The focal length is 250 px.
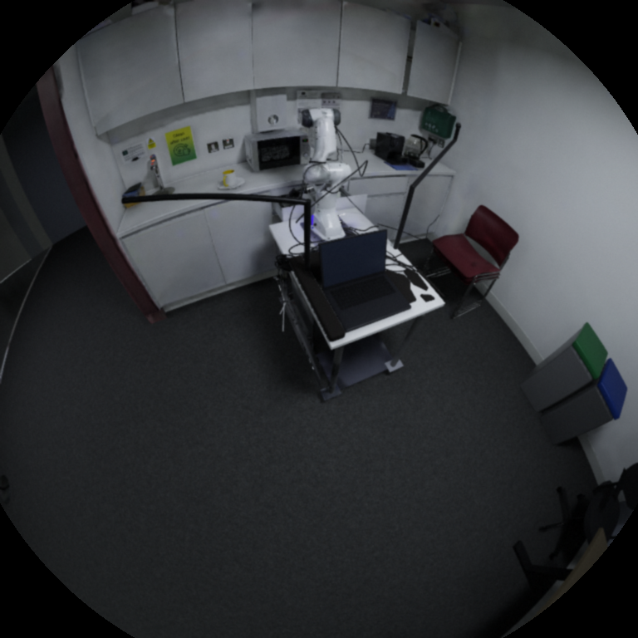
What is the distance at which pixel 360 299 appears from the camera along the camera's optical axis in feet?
3.540

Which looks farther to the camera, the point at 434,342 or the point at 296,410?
the point at 434,342

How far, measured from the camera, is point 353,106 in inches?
65.25

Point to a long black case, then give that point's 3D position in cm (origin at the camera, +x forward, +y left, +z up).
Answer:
(326, 311), at (100.7, -3.1, 2.8)

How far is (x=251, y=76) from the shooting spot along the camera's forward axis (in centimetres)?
103.4

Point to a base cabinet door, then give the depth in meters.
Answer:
[181, 253], 1.559 meters

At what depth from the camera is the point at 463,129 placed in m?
1.614

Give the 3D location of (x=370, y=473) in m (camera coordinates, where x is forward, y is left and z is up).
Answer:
(1.308, -0.312, -0.930)

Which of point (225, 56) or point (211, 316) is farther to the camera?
point (211, 316)

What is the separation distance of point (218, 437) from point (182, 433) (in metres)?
0.260

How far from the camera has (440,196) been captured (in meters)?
2.159

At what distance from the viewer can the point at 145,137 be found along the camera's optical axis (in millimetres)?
1200

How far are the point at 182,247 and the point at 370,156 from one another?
175.1cm

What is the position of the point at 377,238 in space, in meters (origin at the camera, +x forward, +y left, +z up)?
(1.051, -0.255, 0.350)

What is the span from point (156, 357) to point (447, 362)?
7.415ft

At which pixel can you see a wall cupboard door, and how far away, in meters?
(153, 87), 0.803 meters

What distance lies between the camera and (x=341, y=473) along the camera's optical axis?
1312 millimetres

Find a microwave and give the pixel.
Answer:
(292, 146)

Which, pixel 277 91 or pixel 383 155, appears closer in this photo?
pixel 277 91

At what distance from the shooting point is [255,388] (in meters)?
1.614

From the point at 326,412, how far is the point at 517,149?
250.0cm
